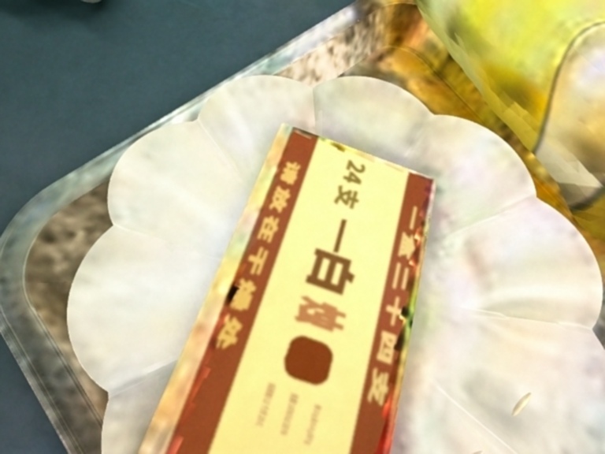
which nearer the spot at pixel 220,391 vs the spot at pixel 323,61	The spot at pixel 220,391.
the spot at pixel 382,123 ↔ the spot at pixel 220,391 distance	12.0 centimetres.
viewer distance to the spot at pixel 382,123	12.2 centimetres.
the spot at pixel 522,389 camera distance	9.6 centimetres.
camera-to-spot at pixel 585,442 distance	8.4 centimetres.
